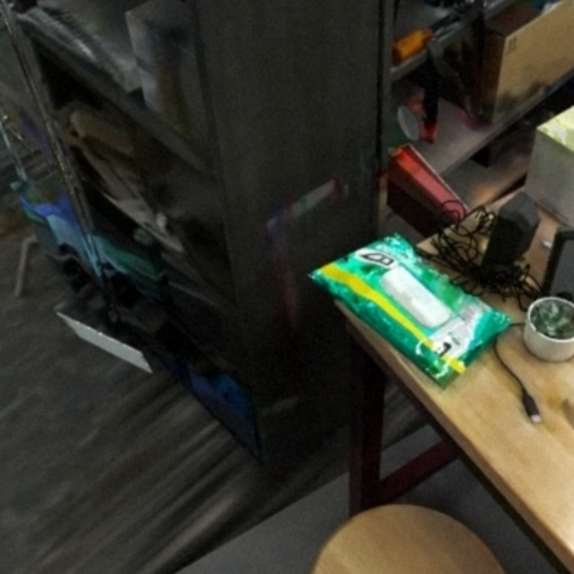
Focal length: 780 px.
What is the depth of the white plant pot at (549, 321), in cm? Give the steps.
Real size: about 9.4 cm
Edge pixels: (543, 358), (563, 299)
Size in the image = sqrt((563 - 543)^2 + (358 - 299)^2) = 62 px
Distance = focal length * real size / size in the image = 780 * 9.4 / 62 = 118.3 cm
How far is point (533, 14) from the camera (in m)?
1.804
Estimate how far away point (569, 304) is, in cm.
115.7
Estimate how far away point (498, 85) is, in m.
1.849
